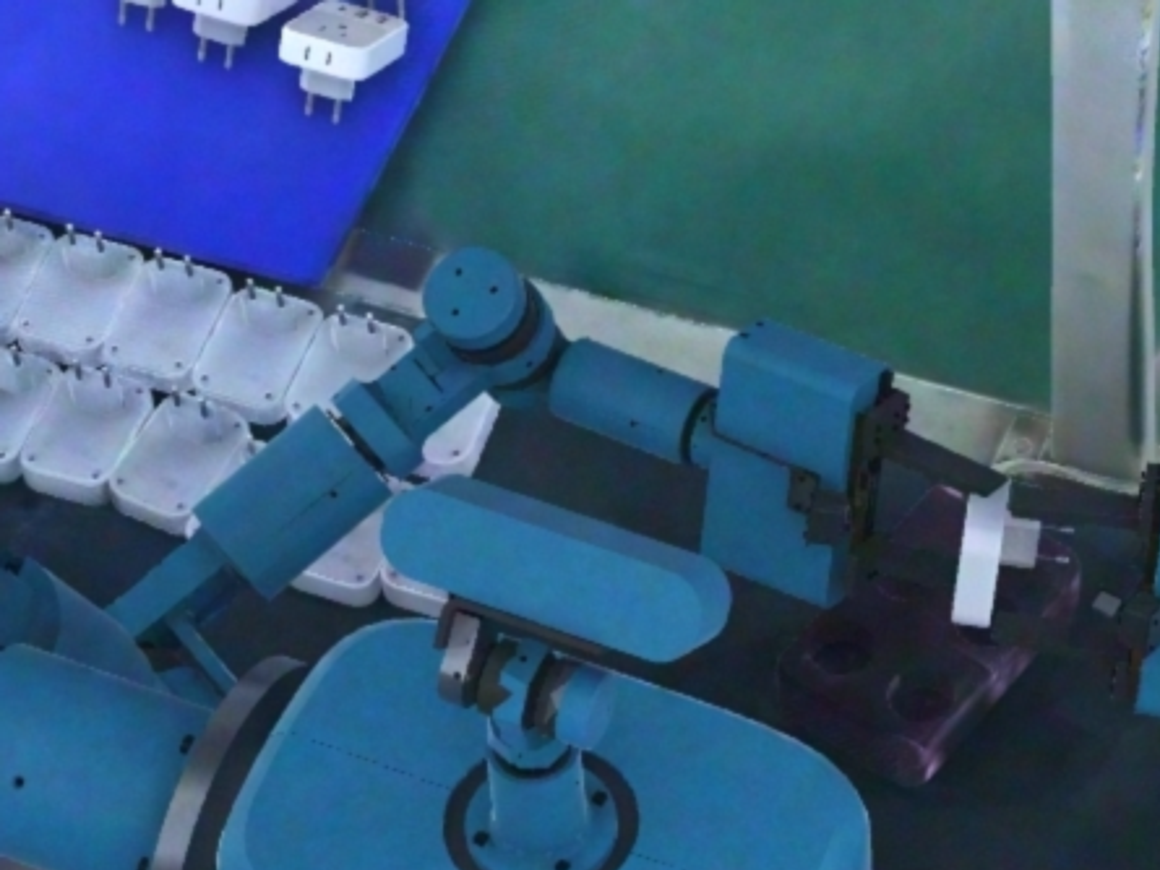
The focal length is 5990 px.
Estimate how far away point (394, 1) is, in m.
3.833
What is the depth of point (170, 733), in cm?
289.7
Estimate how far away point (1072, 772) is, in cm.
351.6
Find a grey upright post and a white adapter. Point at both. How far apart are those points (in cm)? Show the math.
Grey upright post: pixel (1116, 251), depth ≈ 343.0 cm
White adapter: pixel (999, 530), depth ≈ 325.0 cm
Gap in the image plane ≈ 17.9 cm
Depth gap = 343.0 − 325.0 = 18.0 cm
Total distance = √(gap in the image plane² + depth gap²) = √(17.9² + 18.0²) = 25.4 cm
